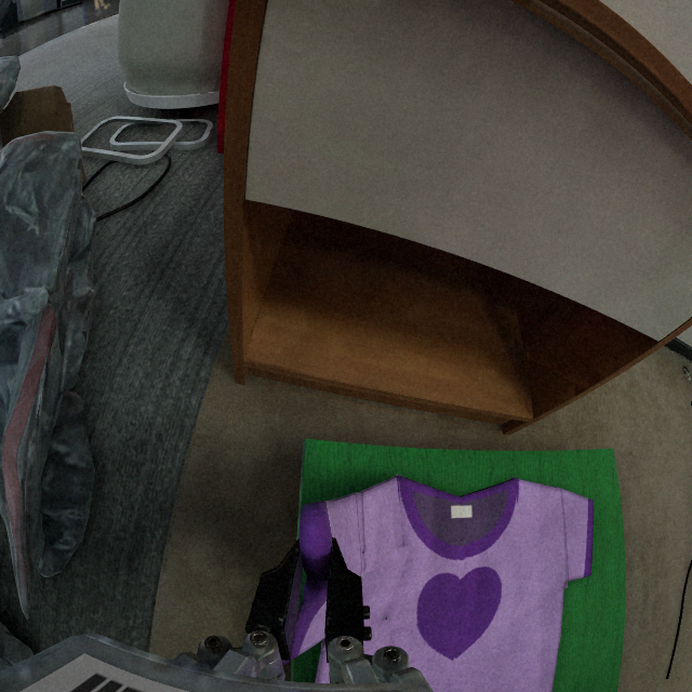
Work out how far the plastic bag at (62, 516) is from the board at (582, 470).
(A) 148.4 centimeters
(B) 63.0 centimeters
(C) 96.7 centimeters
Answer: B
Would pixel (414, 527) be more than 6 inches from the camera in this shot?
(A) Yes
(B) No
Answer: A
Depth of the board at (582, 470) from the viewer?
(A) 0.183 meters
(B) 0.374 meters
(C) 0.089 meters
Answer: B
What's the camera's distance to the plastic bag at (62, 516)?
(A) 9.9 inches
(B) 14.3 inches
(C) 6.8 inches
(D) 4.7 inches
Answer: A
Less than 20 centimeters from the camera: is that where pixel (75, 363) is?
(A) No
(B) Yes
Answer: A
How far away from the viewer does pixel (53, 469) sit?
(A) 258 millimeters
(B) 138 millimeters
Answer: A
